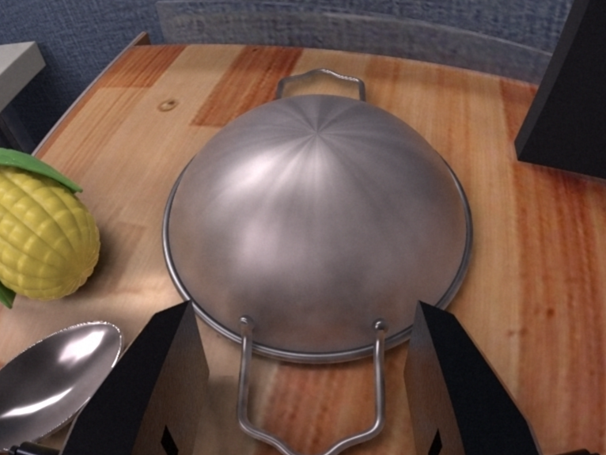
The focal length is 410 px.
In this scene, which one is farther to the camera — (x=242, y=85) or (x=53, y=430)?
(x=242, y=85)

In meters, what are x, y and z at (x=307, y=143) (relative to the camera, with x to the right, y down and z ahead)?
(0.001, -0.021, 0.104)

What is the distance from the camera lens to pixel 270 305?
3.91 inches

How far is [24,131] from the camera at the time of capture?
0.30 m

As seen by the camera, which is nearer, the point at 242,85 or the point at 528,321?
the point at 528,321

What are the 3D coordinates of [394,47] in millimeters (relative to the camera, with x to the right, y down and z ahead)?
(47, -93, 197)

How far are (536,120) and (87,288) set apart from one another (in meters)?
0.16

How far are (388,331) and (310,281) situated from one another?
0.085 feet

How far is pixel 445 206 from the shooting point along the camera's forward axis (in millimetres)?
111

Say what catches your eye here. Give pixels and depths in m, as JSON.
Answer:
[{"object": "silver metal container", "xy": [364, 236], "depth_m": 0.097}]

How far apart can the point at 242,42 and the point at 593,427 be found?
0.24 metres

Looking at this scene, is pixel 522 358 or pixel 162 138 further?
pixel 162 138

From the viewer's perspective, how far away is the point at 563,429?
88 mm

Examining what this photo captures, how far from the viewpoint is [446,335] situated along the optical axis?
0.247ft

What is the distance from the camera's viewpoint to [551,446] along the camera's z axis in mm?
86

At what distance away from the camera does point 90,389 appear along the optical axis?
0.09 metres

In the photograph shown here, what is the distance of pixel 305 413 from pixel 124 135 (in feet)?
0.43

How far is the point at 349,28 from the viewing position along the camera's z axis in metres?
0.20
